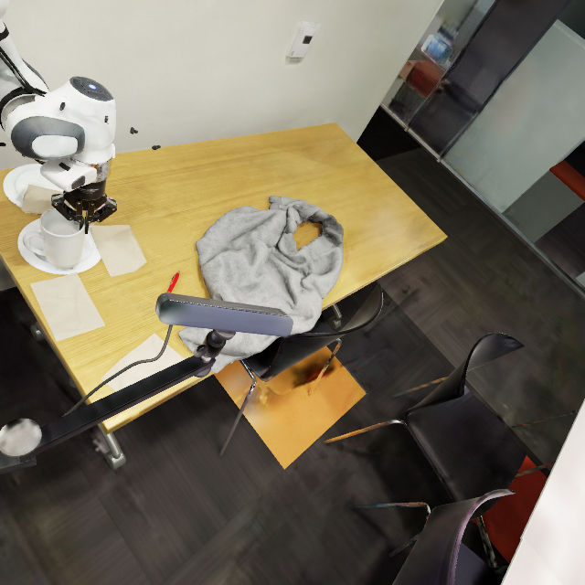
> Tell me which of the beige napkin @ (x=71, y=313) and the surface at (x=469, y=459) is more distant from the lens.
The surface at (x=469, y=459)
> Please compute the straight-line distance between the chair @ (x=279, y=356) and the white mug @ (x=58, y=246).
~0.65 meters
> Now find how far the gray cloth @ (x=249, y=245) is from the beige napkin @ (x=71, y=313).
~0.51 meters
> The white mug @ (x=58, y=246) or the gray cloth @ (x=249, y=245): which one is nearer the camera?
The white mug
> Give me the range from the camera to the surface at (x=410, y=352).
~2.47 meters
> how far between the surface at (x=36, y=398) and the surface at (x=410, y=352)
~1.86 meters
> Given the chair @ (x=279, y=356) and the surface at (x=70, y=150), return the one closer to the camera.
The surface at (x=70, y=150)
